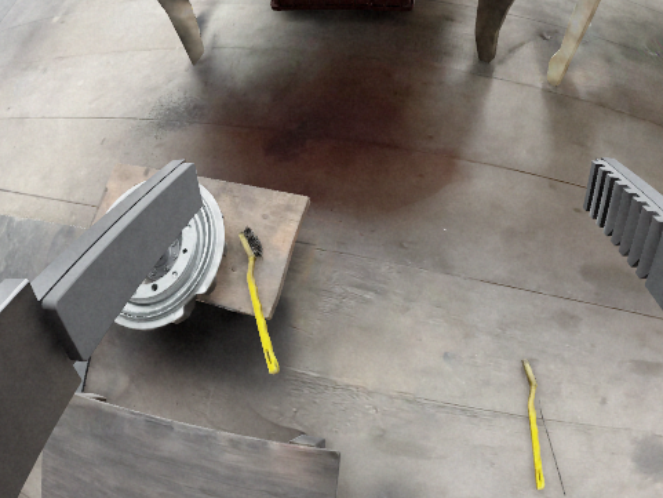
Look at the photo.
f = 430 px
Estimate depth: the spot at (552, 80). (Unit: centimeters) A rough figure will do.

About 66 centimeters.

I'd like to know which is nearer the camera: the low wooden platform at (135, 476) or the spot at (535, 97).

The low wooden platform at (135, 476).

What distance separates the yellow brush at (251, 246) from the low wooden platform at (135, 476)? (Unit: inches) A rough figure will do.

About 14 inches.

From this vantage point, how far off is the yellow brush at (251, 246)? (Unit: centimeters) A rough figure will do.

About 55 centimeters.

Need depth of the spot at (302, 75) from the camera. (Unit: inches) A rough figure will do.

About 29 inches.

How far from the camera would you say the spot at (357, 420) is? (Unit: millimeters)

About 545 millimeters.

